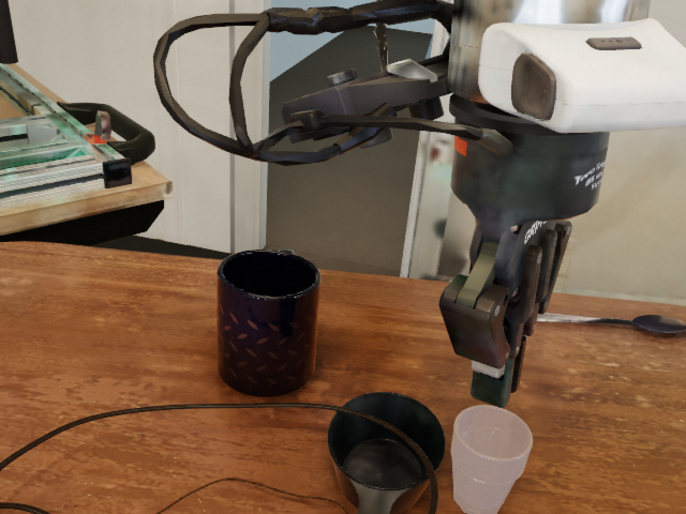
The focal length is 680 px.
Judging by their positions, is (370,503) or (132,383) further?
(132,383)

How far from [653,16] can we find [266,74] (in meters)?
1.094

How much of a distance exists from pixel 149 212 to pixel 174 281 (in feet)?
1.036

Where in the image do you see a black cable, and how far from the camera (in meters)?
(435,503), 0.410 meters

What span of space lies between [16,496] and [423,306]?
394mm

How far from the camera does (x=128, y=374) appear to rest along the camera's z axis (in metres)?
0.562

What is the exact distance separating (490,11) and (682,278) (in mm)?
1934

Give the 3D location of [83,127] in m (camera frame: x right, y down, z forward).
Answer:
(-0.395, -0.196, 1.025)

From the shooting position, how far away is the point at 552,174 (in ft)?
1.019

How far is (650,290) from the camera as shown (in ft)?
6.617

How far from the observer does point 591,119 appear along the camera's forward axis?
0.246 meters

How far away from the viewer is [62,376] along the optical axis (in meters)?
0.555

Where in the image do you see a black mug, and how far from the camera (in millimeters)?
[251, 363], 529 millimeters

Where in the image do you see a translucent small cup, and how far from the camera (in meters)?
(505,451), 0.465 meters

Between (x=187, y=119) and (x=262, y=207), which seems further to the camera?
(x=262, y=207)

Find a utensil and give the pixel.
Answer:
(654, 326)

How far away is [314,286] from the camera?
0.522 m

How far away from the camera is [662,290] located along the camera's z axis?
6.583ft

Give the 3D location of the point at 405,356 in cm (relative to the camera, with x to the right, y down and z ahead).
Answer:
(5.7, 8.9, 60.9)

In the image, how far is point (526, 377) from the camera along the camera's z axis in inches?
23.35

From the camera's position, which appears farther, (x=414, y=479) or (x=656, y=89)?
(x=414, y=479)
